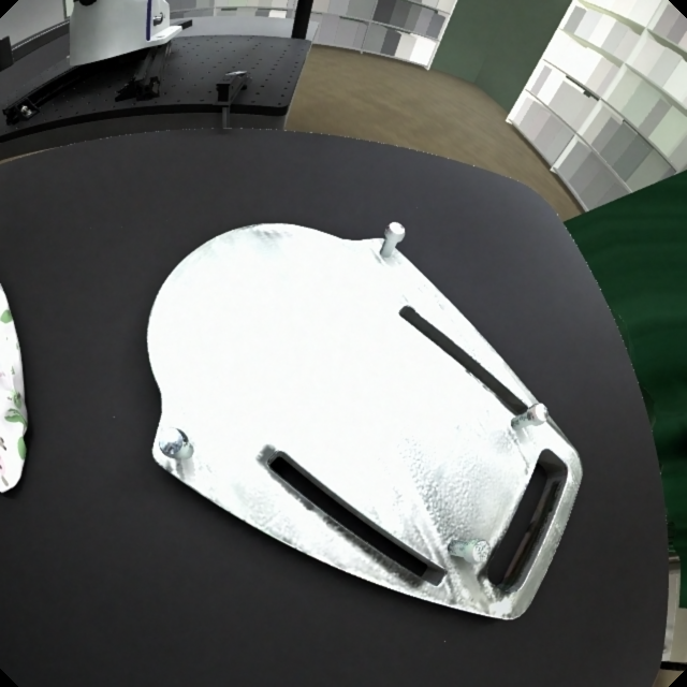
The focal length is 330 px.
Is the gap between the camera and the metal plate at (331, 310) smaller than 14 cm?
=> no
If I'm looking through this camera, how far away is the spot at pixel (414, 647) in centimeters? No need to be exact. Reply in plain English.
=> It's roughly 12 cm from the lens.
Estimate how far the spot at pixel (47, 464) lies from the metal plate at (331, 310) in the physical scene. (in centimeters) No need to be exact. Reply in plain English.
=> That's roughly 19 cm.
Work out how far the spot at pixel (315, 418) is from the camera's viewpoint. (in centimeters) No need to be exact. Reply in plain English.
=> Estimated at 15 cm.
